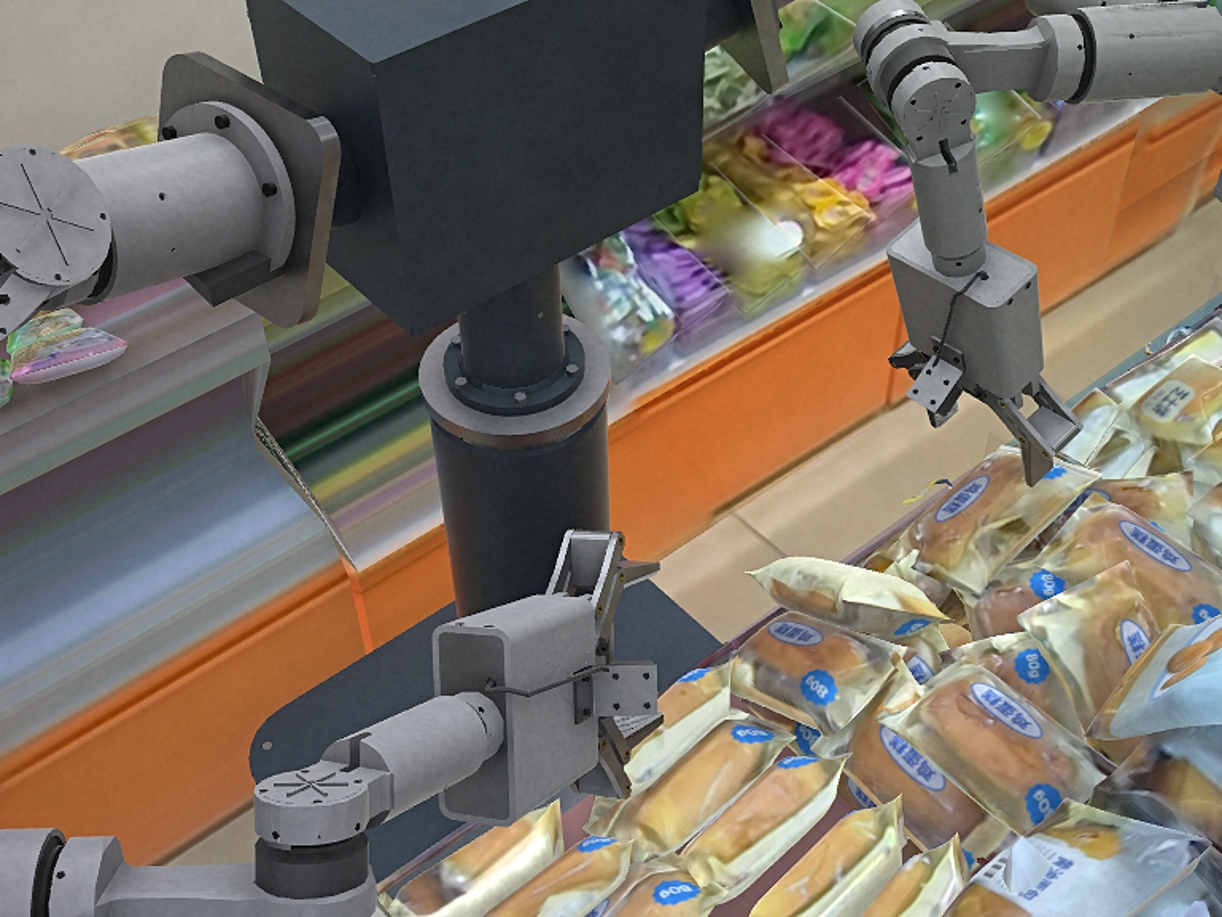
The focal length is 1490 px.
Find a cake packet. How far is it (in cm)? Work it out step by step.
Position in the image: (998, 529)
Opposite edges: (958, 480), (1024, 547)
Size in the image = √((1024 - 958)² + (547 - 480)²) = 94 px
True size ≈ 7.7 cm
Depth = focal length × true size / size in the image = 1490 × 7.7 / 94 = 122.1 cm
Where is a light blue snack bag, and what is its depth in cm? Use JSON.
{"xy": [1157, 699], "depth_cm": 88.1}
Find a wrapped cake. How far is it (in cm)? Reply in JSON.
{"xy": [718, 752], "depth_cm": 106.9}
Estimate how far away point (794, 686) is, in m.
1.069
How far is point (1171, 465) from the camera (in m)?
1.278
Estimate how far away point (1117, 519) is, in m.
1.111
